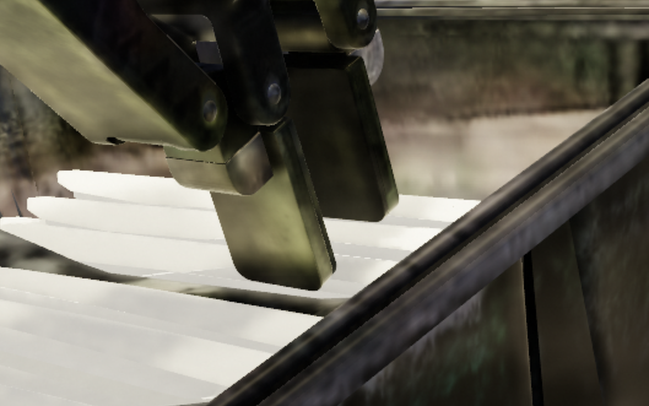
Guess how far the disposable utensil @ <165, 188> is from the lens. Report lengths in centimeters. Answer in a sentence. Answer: The distance between the lens and the disposable utensil @ <165, 188> is 43.7 cm.
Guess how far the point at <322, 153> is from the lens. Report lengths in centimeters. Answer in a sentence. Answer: The distance between the lens and the point at <322, 153> is 36.8 cm.
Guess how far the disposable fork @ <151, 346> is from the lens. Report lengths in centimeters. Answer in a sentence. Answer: The distance between the lens and the disposable fork @ <151, 346> is 30.9 cm.
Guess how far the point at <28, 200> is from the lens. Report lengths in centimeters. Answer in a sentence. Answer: The distance between the lens and the point at <28, 200> is 44.7 cm.
